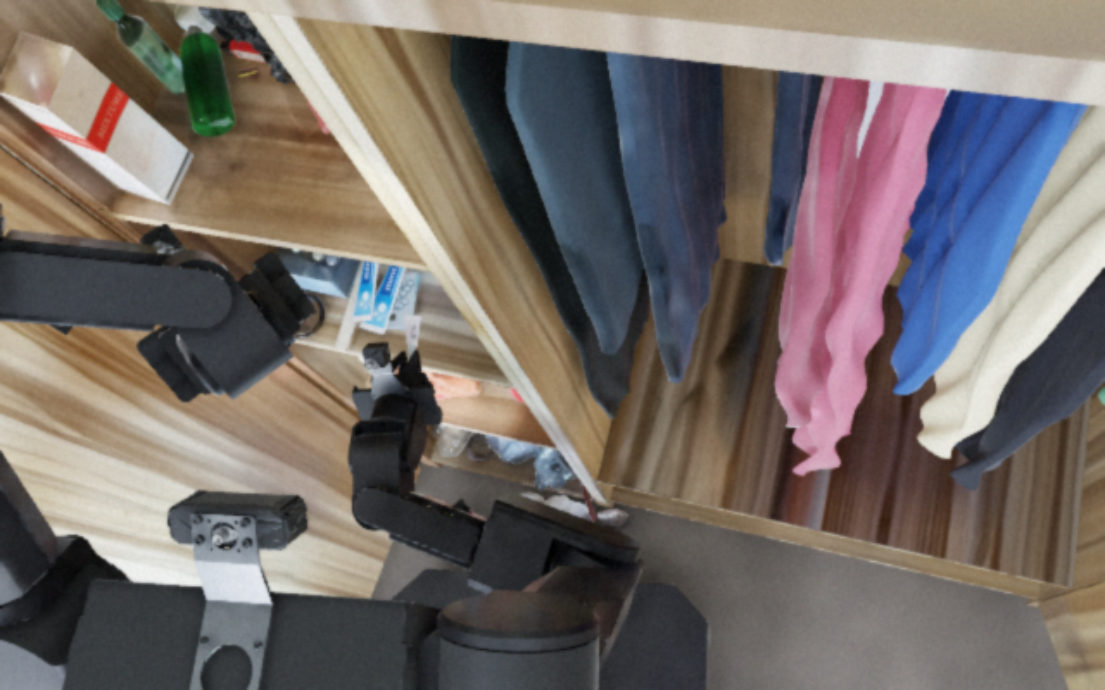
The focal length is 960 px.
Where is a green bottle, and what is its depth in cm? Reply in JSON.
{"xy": [202, 61], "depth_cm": 102.6}
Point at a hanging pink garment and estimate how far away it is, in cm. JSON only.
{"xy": [803, 325], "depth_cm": 91.6}
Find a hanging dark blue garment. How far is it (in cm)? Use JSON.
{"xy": [662, 152], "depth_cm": 90.2}
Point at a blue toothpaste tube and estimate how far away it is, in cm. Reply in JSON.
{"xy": [366, 304], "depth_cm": 135.8}
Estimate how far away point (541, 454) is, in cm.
200.8
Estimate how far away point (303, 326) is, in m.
1.379
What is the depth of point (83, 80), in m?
0.869
